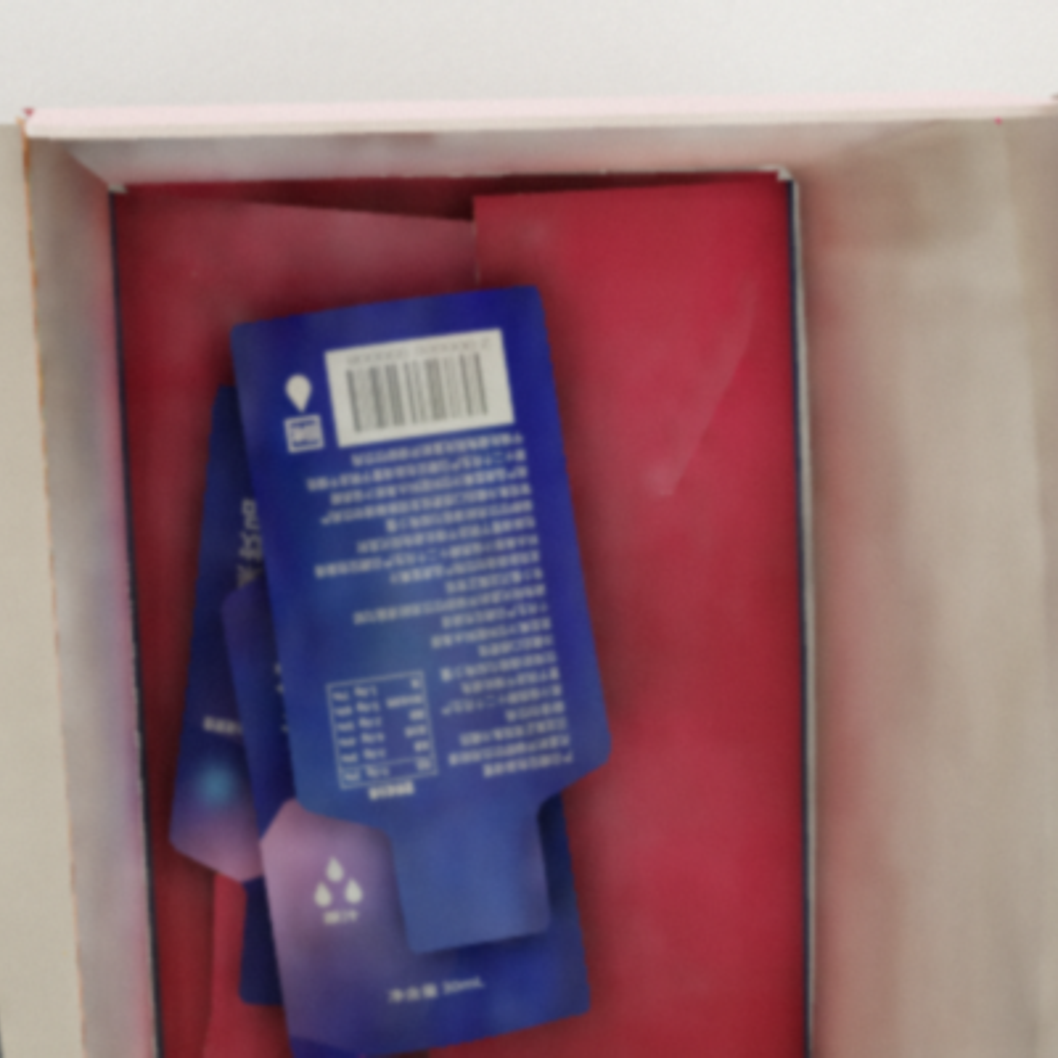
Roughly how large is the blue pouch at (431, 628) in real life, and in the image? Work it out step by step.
Real size: about 13.4 cm
Endpoints: (381, 301), (480, 941)
Apparent size = sqrt((480 - 381)^2 + (941 - 301)^2) = 648 px
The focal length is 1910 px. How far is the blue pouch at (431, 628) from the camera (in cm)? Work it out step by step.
Distance from the camera = focal length * real size / apparent size = 1910 * 13.4 / 648 = 39.5 cm
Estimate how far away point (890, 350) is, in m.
0.383
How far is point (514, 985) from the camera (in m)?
0.410
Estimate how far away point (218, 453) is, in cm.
40.8
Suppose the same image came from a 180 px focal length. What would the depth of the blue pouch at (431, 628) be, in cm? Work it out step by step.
Distance from the camera = focal length * real size / apparent size = 180 * 13.4 / 648 = 3.7 cm
